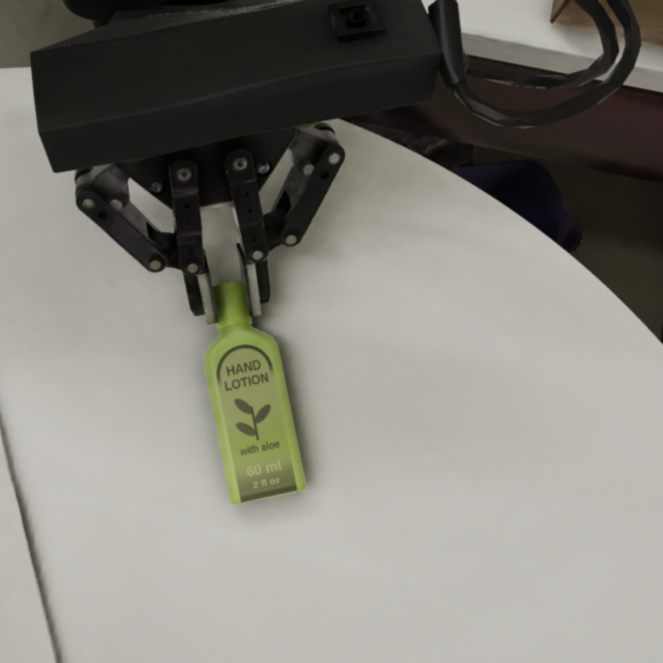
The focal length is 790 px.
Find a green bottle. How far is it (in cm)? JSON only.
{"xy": [262, 393], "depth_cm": 42.3}
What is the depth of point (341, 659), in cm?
43.2
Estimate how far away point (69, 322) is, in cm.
45.2
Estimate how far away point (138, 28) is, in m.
0.265
